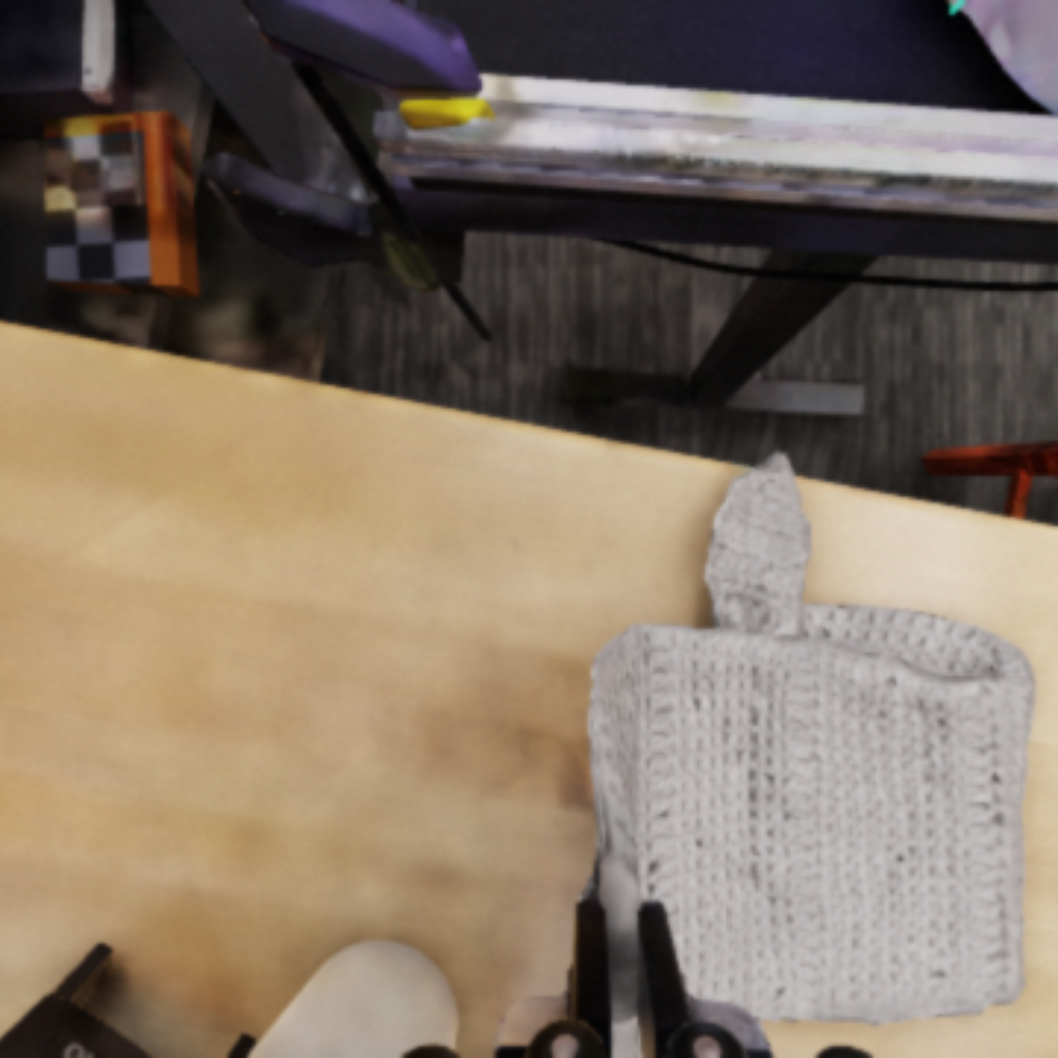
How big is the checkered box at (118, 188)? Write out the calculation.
Actual size ~ 20.4 cm
Edges: (115, 114), (124, 293)
Size in the image = sqrt((124 - 115)**2 + (293 - 114)**2) = 179 px
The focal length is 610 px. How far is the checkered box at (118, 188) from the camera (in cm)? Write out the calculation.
Depth = focal length * actual size / size in the image = 610 * 20.4 / 179 = 69.5 cm
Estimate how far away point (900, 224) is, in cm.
26.9
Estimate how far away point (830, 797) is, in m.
0.211
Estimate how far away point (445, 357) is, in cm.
120.4
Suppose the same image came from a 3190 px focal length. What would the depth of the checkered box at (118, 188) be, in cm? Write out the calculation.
Depth = focal length * actual size / size in the image = 3190 * 20.4 / 179 = 363.6 cm
